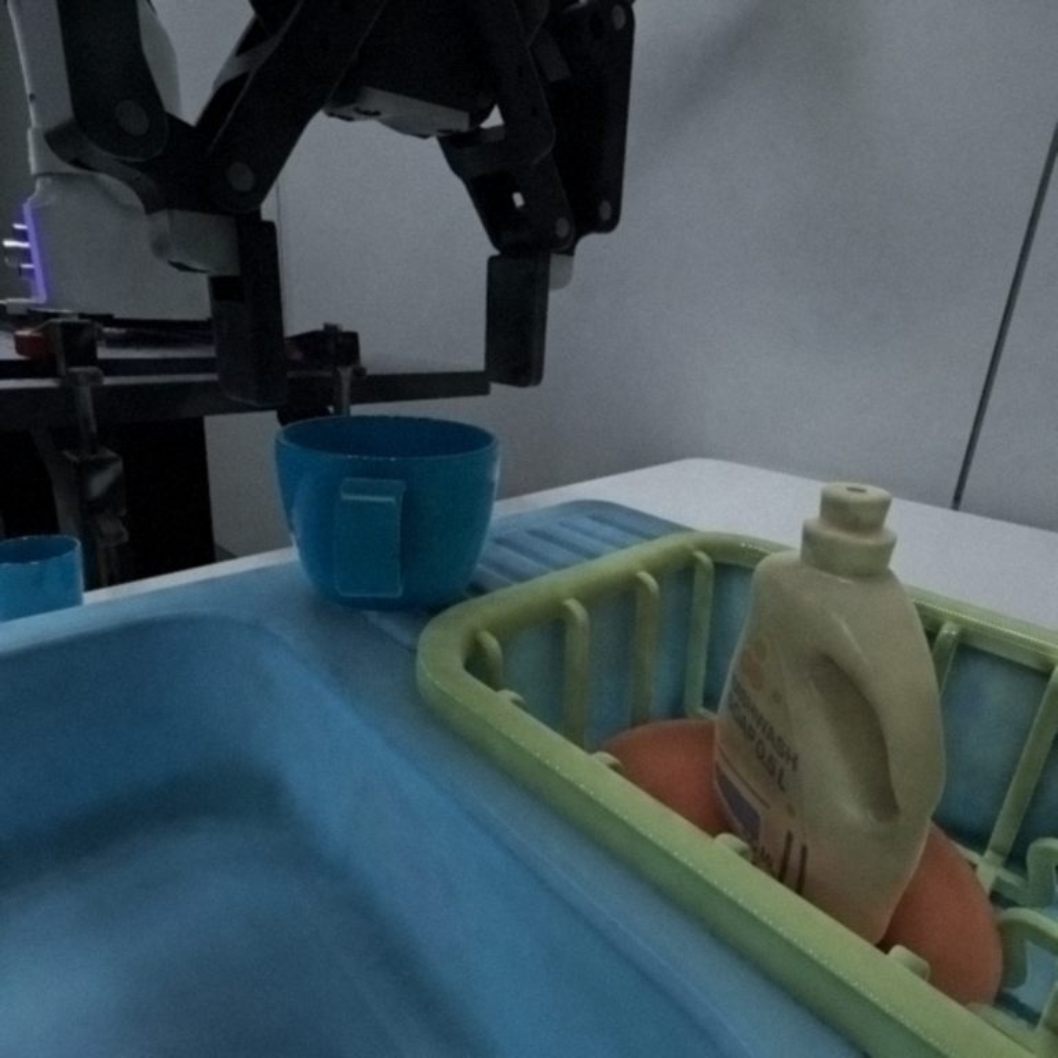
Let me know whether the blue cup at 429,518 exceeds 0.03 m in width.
yes
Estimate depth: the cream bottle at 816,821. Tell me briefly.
0.138 m or so.
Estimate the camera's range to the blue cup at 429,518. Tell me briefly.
Estimated at 0.155 m.
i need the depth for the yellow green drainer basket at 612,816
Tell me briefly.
Approximately 0.100 m.
